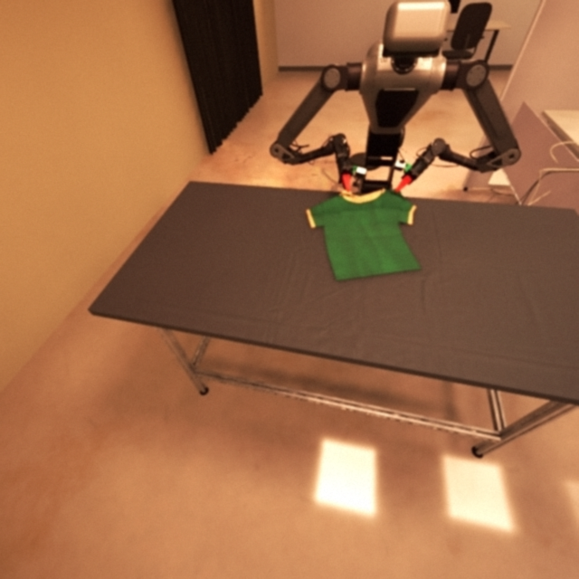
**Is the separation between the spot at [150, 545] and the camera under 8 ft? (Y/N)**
Y.

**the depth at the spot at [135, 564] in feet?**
4.1 ft.

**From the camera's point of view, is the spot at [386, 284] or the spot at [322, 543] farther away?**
The spot at [322, 543].

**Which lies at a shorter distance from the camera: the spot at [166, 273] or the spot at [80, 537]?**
The spot at [166, 273].

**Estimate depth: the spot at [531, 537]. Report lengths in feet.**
4.1 ft.

